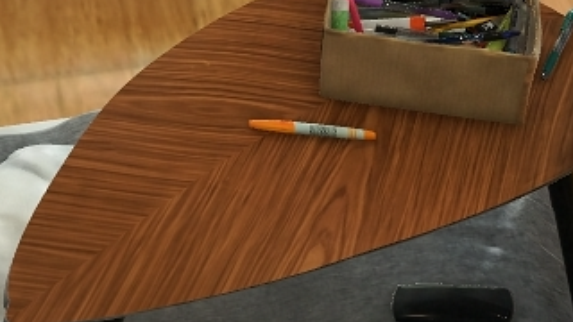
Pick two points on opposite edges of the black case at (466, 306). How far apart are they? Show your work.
Actual size ≈ 15.9 cm
Edges: (392, 306), (515, 306)
Size in pixels = 515 - 392 = 123 px
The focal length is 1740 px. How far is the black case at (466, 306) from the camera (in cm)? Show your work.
Depth = focal length * actual size / size in pixels = 1740 * 15.9 / 123 = 224.9 cm
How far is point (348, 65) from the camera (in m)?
1.89
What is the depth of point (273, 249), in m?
1.77
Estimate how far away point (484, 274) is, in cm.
232.5
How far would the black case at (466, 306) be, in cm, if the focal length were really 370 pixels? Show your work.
Depth = focal length * actual size / size in pixels = 370 * 15.9 / 123 = 47.8 cm
